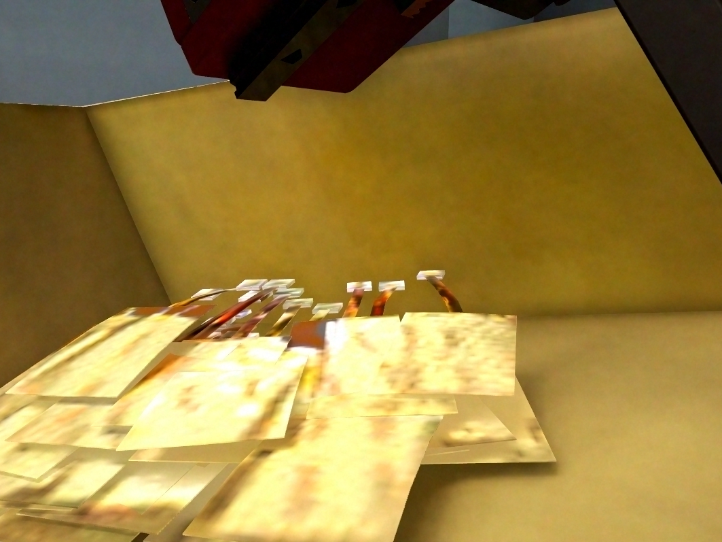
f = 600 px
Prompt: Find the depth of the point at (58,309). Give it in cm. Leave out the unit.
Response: 14.8

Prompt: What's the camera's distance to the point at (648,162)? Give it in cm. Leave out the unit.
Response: 17.5

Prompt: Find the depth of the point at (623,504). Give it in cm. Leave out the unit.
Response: 8.2

